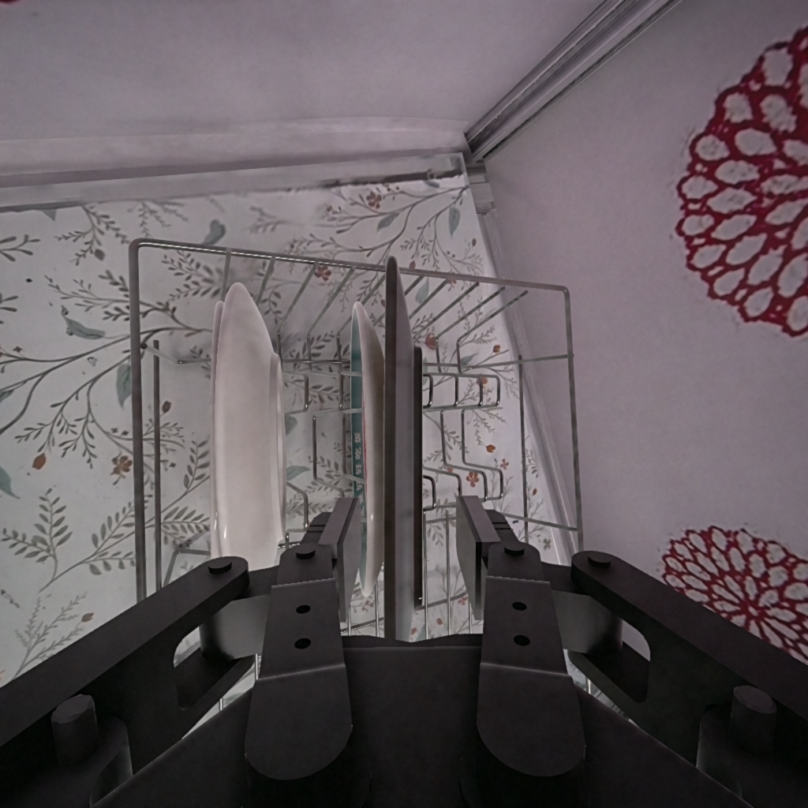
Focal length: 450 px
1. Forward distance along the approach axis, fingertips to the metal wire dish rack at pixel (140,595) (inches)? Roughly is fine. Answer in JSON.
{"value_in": 3}
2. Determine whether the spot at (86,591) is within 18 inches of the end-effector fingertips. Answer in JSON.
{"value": true}
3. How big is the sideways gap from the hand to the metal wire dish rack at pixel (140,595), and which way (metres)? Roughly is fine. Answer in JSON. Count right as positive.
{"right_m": -0.14}
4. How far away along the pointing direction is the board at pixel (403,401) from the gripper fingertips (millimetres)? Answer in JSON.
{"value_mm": 67}
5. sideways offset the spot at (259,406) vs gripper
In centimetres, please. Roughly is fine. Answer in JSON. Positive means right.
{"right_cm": -7}
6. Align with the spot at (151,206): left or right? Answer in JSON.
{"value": "left"}
